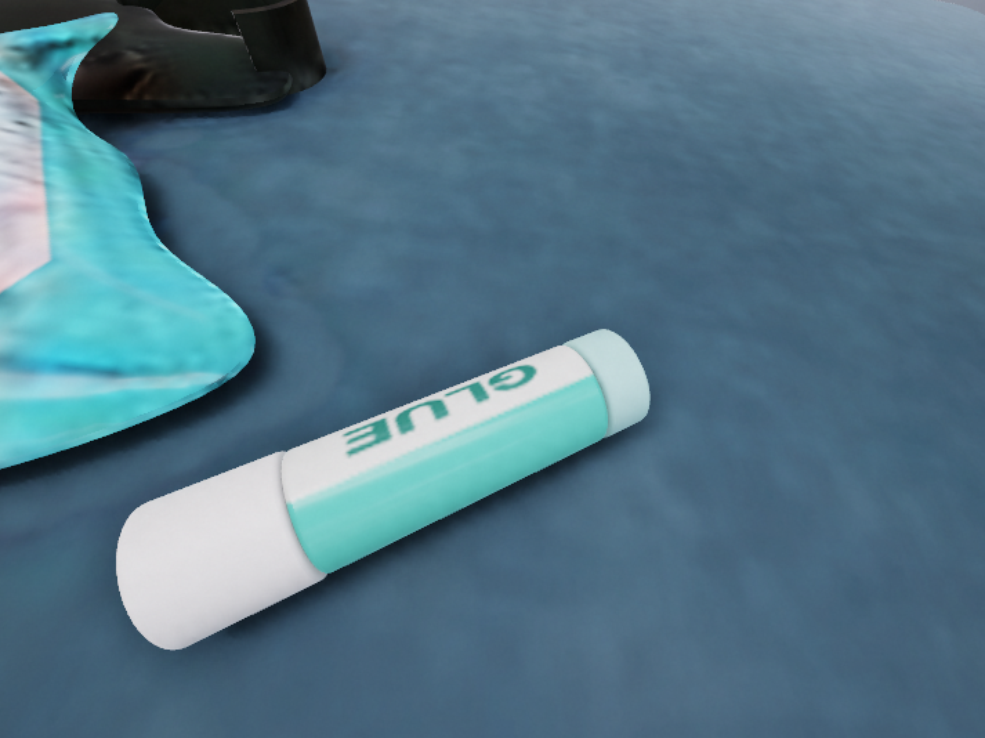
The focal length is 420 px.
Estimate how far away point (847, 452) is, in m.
0.107
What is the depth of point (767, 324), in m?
0.131
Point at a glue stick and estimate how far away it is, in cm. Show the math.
Position in the image: (354, 503)
Endpoints: (291, 520), (634, 352)
Size in the image = √((634 − 291)² + (520 − 352)²) = 382 px
Physical size ≈ 6.9 cm
Depth = focal length × physical size ÷ size in the image = 420 × 6.9 ÷ 382 = 7.6 cm
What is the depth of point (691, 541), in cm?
9.2
